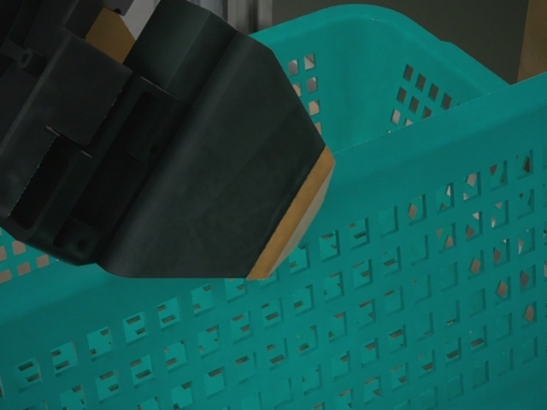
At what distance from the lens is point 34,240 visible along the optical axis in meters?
0.307

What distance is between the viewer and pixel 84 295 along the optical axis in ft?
1.229

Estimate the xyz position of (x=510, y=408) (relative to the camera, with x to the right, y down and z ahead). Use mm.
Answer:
(79, 68, 482)

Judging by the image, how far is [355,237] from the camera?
80.5 centimetres

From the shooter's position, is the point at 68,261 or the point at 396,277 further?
the point at 396,277

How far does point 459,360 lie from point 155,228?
175mm

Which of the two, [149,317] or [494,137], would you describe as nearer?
[149,317]

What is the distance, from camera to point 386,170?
1.373ft

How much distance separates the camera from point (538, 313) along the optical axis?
0.477m

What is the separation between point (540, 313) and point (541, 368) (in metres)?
0.022

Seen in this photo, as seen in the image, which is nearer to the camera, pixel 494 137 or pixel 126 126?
pixel 126 126

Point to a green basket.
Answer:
(32, 329)

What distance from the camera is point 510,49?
233.4 centimetres

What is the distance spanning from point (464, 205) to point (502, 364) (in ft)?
0.519

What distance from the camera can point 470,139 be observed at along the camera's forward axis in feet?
1.421

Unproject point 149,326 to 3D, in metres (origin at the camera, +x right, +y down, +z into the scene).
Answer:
(-0.033, 0.033, 0.390)

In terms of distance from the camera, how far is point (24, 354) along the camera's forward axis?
371 millimetres

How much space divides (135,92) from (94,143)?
0.014 metres
